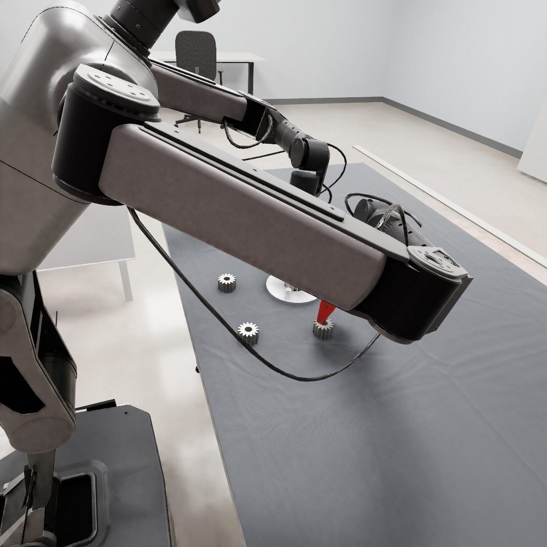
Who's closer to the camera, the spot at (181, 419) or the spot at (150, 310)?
The spot at (181, 419), by the look of it.
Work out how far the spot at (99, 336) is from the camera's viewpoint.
The camera is 2.11 meters from the spot at (99, 336).
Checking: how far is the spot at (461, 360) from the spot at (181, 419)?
Looks like 1.27 meters.
